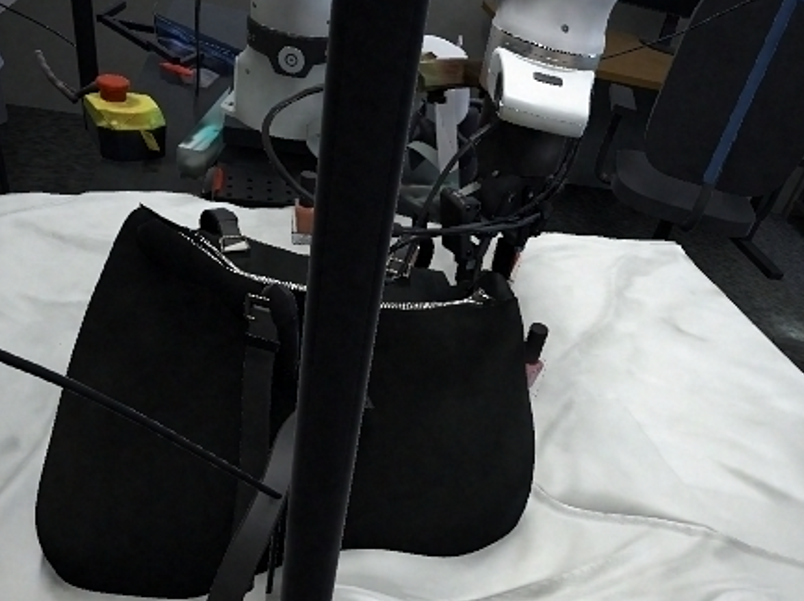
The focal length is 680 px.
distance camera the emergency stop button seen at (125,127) Roughly 93.5 cm.
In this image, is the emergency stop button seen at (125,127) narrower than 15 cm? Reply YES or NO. YES.
